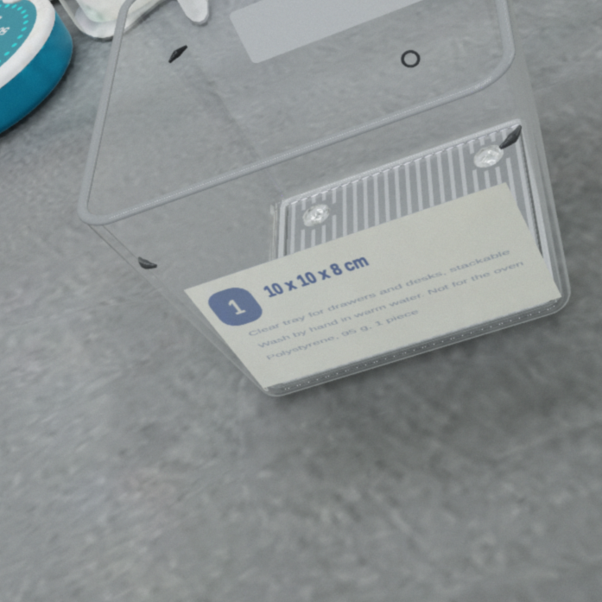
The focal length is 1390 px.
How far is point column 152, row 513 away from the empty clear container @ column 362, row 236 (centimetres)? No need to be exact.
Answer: 9cm
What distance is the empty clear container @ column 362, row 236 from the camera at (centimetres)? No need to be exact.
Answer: 30cm
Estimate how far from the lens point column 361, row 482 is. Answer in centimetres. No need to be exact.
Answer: 32cm
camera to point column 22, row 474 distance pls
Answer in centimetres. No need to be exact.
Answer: 38cm
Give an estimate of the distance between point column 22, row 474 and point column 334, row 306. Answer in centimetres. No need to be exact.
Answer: 11cm
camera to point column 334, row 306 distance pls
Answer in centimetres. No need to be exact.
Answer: 32cm
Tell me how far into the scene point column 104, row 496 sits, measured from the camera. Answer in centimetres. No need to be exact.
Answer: 36cm
